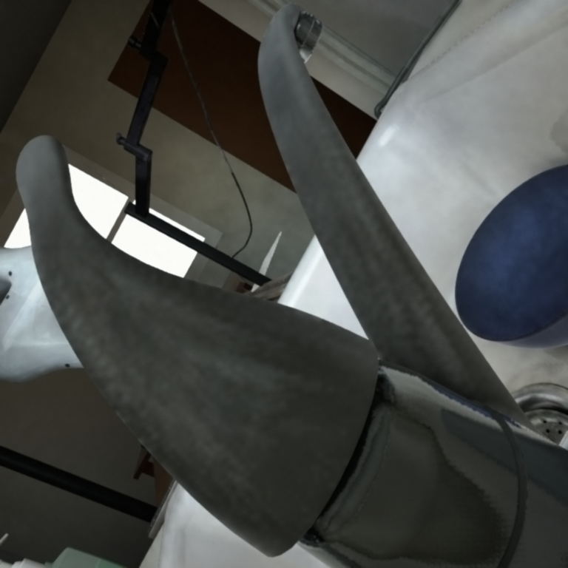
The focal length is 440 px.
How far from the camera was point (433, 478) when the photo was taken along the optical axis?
0.244ft

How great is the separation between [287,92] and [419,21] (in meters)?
1.299

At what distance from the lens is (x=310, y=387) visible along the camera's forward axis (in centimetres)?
7.3

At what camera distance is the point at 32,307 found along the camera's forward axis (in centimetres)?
67.0

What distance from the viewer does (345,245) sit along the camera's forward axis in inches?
5.47

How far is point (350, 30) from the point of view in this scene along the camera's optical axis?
144.2 cm

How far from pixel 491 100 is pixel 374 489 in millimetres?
420

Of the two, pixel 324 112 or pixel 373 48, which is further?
pixel 373 48

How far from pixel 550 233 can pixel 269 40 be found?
1.214ft

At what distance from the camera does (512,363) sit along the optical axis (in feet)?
1.445

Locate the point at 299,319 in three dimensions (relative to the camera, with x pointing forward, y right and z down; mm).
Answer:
(85, 3, 7)

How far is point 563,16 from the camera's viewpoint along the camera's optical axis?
0.288m

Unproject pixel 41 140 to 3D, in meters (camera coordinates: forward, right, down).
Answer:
(0.127, -0.070, -0.041)

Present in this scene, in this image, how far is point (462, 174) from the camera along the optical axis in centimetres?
53.0

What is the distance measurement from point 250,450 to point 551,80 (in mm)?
384

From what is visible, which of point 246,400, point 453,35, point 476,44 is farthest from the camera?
point 453,35

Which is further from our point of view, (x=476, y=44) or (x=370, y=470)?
(x=476, y=44)

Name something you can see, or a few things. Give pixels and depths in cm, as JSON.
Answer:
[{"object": "faucet spout", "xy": [345, 210], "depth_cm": 14.1}, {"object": "faucet control", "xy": [240, 421], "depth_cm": 7.0}]
